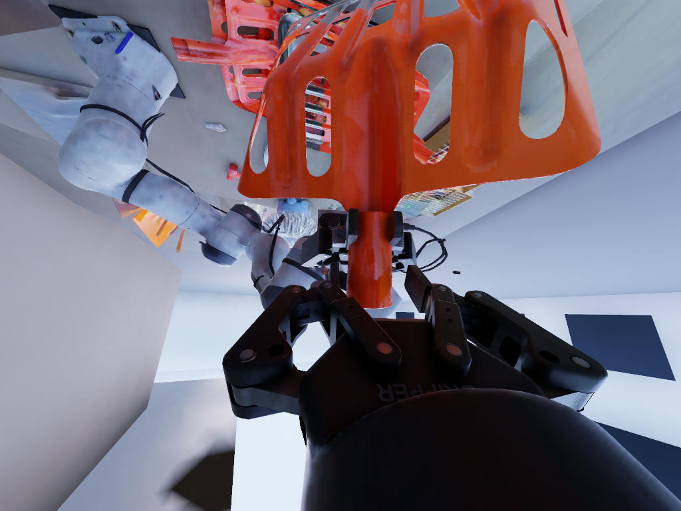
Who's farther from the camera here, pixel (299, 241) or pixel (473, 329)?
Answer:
Pixel (299, 241).
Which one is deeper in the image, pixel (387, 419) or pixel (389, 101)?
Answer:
Pixel (389, 101).
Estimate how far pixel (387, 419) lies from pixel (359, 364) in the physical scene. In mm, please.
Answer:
36 millimetres.
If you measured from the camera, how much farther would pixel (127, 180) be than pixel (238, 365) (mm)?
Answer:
448 millimetres.
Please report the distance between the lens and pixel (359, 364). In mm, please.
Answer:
73 millimetres.
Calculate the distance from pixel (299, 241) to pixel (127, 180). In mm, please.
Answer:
505 millimetres.
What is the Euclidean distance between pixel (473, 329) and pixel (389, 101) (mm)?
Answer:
170 millimetres.
